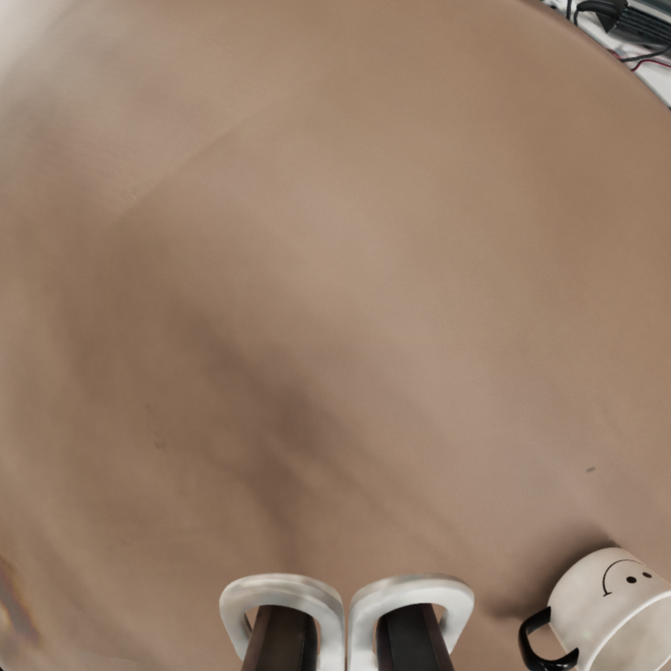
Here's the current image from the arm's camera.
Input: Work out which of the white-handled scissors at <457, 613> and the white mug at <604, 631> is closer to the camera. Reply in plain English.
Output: That would be the white-handled scissors.
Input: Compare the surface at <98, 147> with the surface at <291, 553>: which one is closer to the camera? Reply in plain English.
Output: It looks like the surface at <291, 553> is nearer.
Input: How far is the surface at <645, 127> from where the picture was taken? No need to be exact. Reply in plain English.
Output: About 23 cm.
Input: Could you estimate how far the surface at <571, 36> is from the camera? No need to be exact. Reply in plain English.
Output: Roughly 24 cm from the viewpoint.
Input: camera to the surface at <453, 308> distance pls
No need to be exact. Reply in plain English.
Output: Somewhere near 24 cm.
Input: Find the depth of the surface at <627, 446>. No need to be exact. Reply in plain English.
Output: Roughly 22 cm from the viewpoint.
